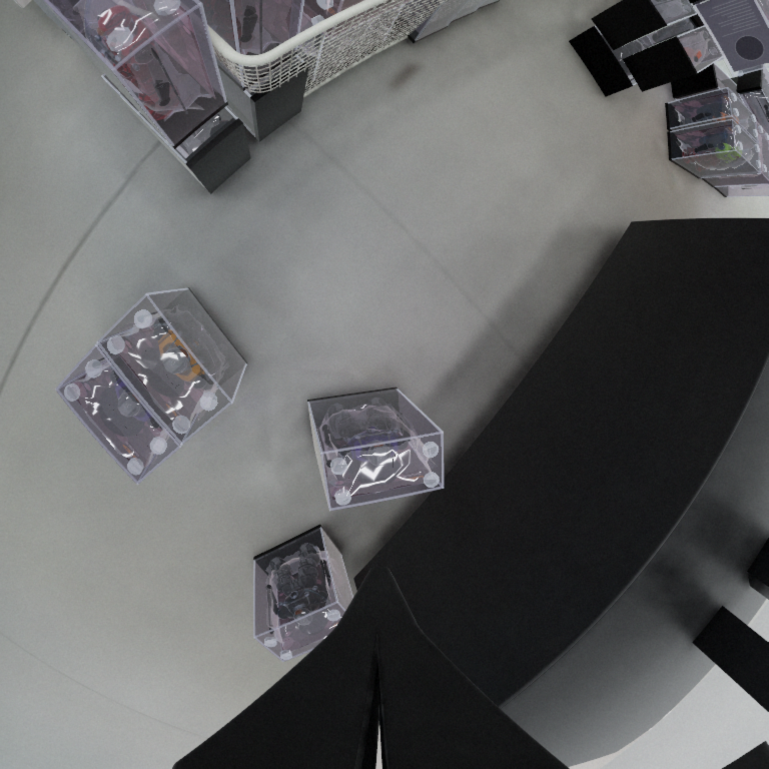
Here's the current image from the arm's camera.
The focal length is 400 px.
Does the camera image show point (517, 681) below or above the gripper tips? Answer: below
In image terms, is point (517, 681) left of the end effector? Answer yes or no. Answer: no
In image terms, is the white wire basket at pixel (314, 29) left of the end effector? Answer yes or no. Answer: yes
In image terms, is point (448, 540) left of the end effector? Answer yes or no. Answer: no
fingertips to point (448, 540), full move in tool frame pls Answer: right by 2.1 inches, down by 5.2 inches and forward by 7.2 inches
